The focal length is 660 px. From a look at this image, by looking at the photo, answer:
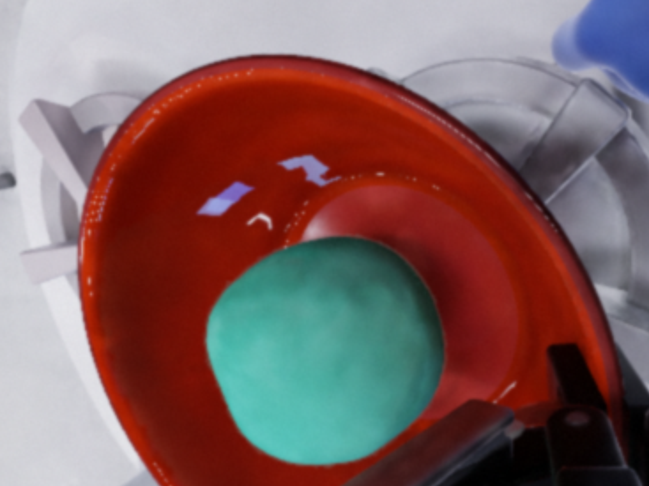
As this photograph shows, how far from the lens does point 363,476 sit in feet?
0.33

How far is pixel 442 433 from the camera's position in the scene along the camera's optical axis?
0.353 feet

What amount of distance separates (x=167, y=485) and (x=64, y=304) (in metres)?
0.21

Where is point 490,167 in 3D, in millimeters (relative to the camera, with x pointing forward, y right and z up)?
(125, 32, 15)

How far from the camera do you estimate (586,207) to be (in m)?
0.21

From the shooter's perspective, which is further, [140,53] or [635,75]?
[140,53]

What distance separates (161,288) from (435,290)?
86 millimetres

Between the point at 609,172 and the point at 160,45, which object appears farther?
the point at 160,45

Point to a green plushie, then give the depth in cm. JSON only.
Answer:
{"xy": [308, 331], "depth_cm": 16.1}

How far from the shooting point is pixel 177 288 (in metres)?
0.22

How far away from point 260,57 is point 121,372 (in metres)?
0.12

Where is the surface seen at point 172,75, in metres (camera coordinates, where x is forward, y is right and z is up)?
(0.301, -0.062, 0.071)

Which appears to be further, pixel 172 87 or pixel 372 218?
pixel 372 218

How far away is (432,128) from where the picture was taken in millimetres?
130

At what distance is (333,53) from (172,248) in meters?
0.10

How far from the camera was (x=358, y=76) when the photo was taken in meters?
0.14

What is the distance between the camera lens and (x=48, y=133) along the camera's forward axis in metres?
0.32

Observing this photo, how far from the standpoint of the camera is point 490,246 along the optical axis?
18.5 centimetres
